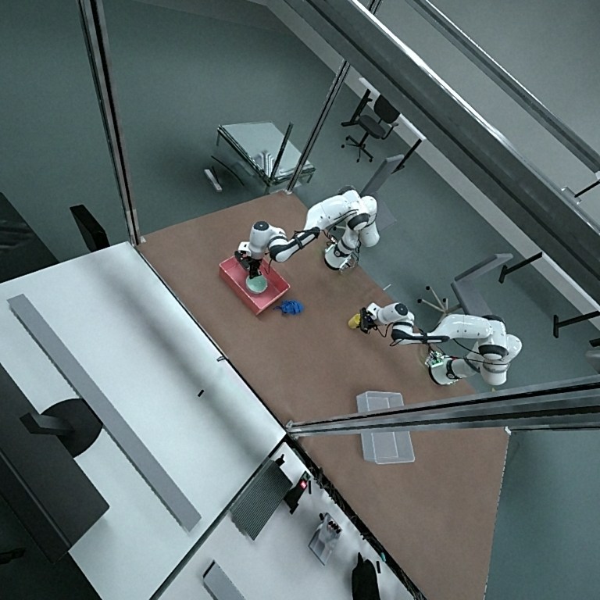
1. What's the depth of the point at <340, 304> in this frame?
About 163.9 centimeters.
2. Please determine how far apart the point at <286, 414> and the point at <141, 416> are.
About 60.0 centimeters.
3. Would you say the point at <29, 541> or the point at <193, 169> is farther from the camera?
The point at <193, 169>.
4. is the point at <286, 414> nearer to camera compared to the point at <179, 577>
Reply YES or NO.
NO.
